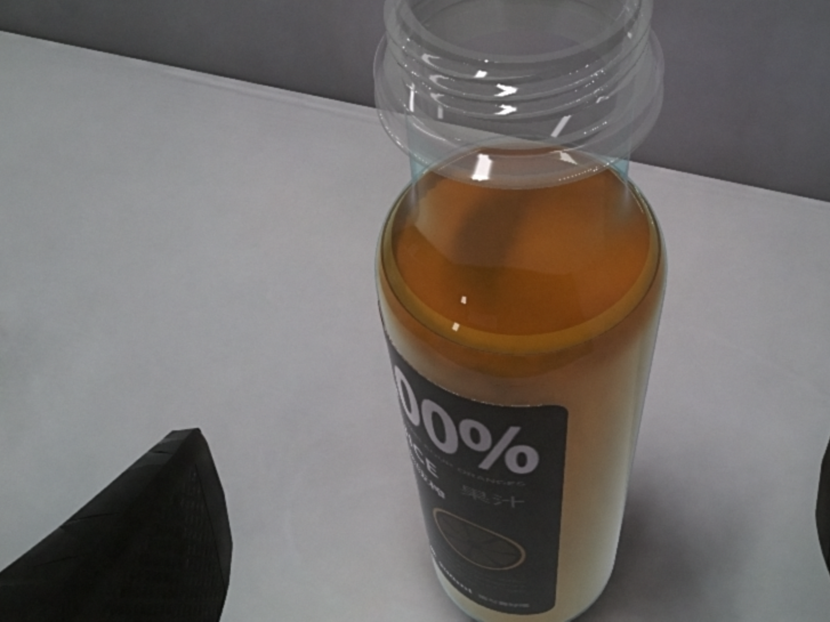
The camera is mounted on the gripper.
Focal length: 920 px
- Does the hand's line of travel pass the spot at pixel (371,57) at a distance of 2.5 cm or less? True or false?
- False.
- State the lateral offset of the spot at pixel (806,336) with respect to the gripper tips.
- Right: 10.3 cm.
- my fingertips and the orange juice bottle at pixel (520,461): how far apart?
- ~5.0 cm.
